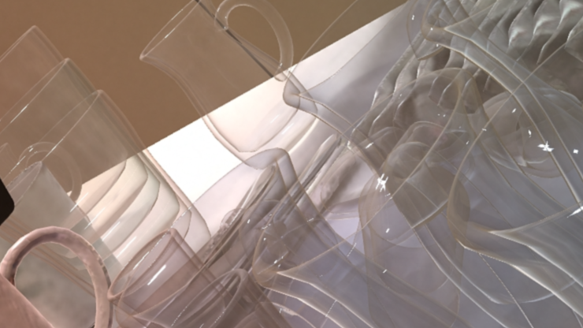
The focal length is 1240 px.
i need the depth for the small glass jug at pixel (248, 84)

2.0 feet.

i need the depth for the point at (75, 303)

2.2 feet.

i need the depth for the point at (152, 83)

6.8 feet.

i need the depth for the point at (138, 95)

6.8 feet.

